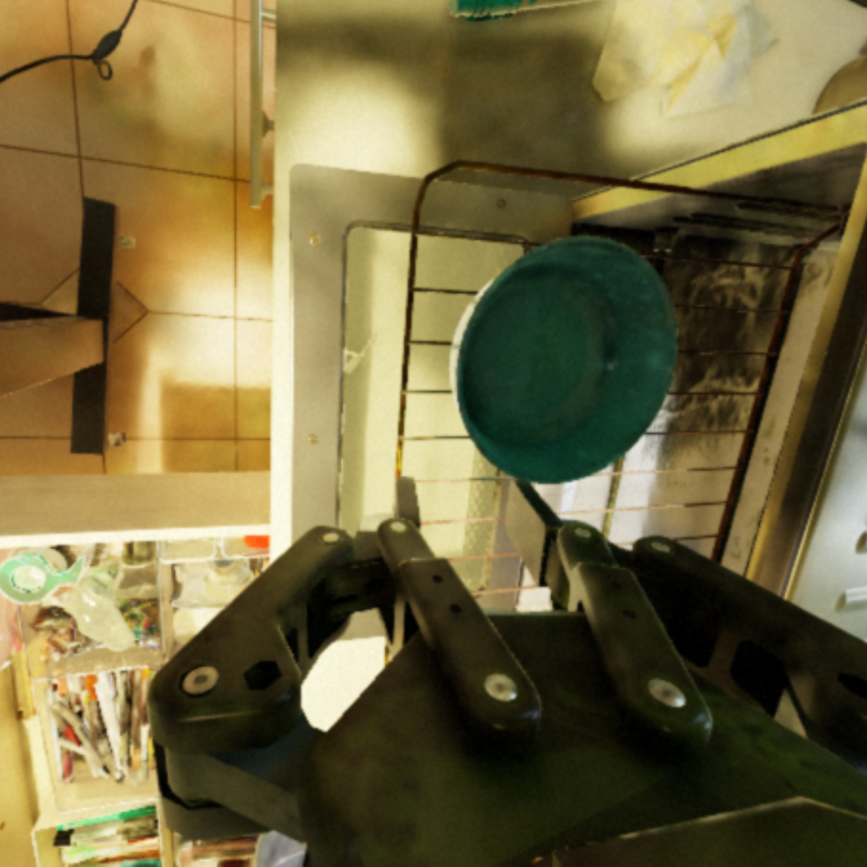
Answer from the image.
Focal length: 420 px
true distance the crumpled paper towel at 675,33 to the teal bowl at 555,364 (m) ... 0.344
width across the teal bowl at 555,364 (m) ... 0.117
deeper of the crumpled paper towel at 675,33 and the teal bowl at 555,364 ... crumpled paper towel
